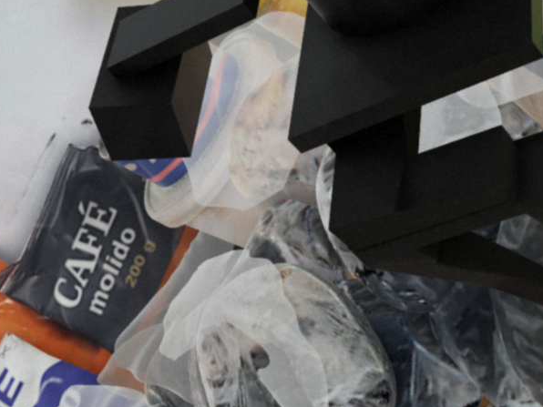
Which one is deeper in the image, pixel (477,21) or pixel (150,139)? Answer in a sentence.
The more distant is pixel (150,139).
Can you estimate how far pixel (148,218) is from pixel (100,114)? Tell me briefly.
39.8 centimetres
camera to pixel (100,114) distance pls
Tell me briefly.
About 35.4 centimetres.
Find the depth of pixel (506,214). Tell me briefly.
Roughly 29.4 centimetres from the viewpoint.
